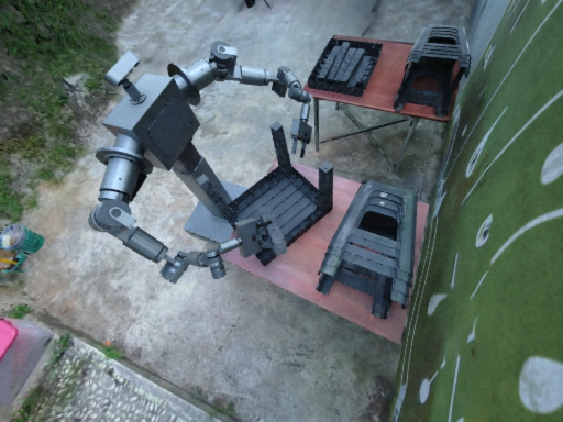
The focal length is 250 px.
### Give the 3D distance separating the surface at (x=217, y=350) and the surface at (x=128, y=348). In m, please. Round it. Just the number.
0.8

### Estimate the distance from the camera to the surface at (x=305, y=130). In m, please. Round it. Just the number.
1.4

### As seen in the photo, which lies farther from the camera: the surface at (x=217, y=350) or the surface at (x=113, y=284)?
surface at (x=113, y=284)

